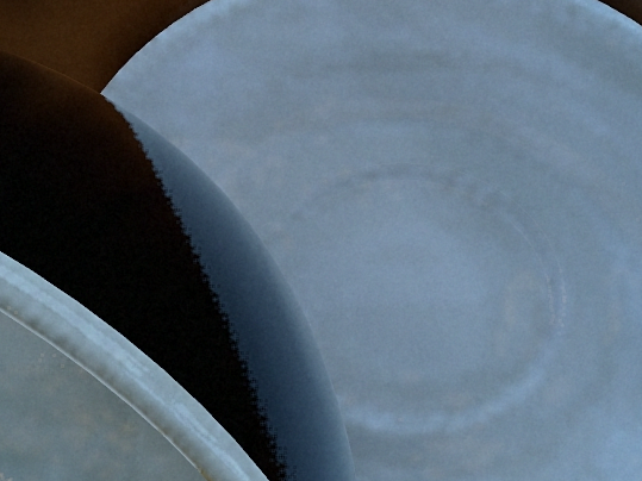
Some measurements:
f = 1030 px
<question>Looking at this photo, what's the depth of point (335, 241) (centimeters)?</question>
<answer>~18.4 centimeters</answer>
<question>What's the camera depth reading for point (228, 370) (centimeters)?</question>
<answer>~7.1 centimeters</answer>
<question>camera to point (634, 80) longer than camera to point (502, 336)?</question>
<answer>no</answer>
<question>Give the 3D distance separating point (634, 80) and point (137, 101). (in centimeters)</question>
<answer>~7.7 centimeters</answer>
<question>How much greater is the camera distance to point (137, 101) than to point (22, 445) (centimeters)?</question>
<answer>~2.3 centimeters</answer>
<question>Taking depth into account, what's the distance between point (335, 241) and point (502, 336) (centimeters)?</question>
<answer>~3.6 centimeters</answer>
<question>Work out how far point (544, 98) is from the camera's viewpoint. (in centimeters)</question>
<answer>~16.1 centimeters</answer>
